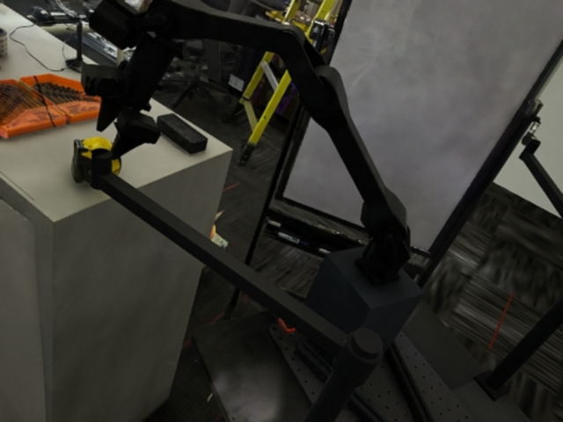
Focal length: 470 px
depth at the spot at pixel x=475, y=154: 4.7 feet
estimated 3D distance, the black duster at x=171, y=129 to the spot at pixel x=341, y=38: 2.0 feet
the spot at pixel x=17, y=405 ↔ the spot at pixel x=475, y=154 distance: 4.7 feet
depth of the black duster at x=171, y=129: 3.4 feet
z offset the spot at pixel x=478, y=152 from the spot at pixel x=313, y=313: 2.9 feet
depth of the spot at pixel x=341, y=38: 4.4 feet
